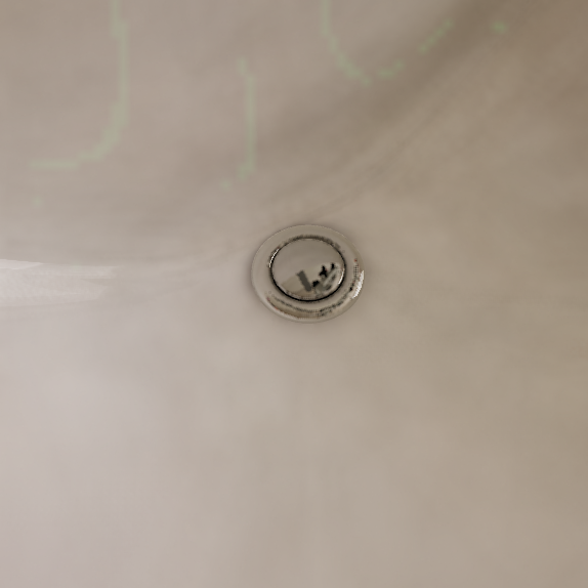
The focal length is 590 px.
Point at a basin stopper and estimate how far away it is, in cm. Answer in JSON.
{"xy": [298, 275], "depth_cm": 27.3}
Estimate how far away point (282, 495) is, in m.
0.212
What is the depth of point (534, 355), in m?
0.242
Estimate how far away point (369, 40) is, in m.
0.255
